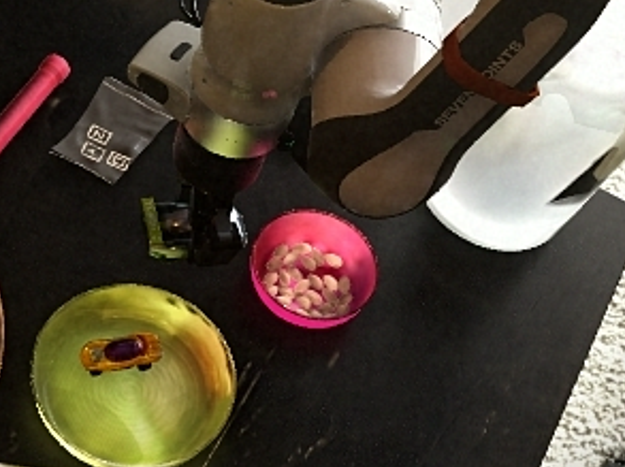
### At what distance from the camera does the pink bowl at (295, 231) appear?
~1.32 metres

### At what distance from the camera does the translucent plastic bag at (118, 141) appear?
~1.34 metres

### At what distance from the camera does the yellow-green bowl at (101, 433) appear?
~1.17 metres

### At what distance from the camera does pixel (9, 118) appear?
~1.30 metres

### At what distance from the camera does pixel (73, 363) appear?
~1.20 metres

